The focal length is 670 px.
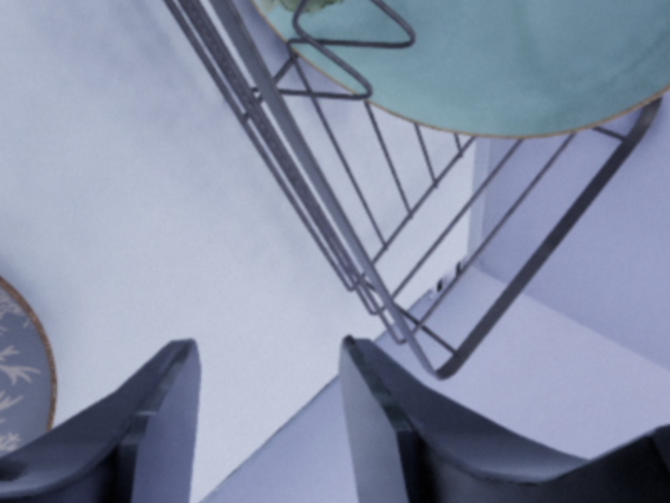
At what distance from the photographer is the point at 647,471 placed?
39 mm

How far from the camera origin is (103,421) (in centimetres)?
9.3

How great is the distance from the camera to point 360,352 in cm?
13.6

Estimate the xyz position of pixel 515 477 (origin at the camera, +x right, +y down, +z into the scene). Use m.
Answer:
(0.016, 0.020, 0.060)

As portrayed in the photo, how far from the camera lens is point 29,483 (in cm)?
6.4

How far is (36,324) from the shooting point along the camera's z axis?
11.56 inches

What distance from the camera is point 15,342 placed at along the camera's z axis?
0.972 ft

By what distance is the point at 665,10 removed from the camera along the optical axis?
26.6 centimetres

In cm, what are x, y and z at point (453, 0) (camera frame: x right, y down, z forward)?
(4.7, -10.2, 30.3)

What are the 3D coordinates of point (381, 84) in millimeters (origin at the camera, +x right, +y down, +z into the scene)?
(21, -81, 353)

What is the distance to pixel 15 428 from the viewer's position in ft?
1.044

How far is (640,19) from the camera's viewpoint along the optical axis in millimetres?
274
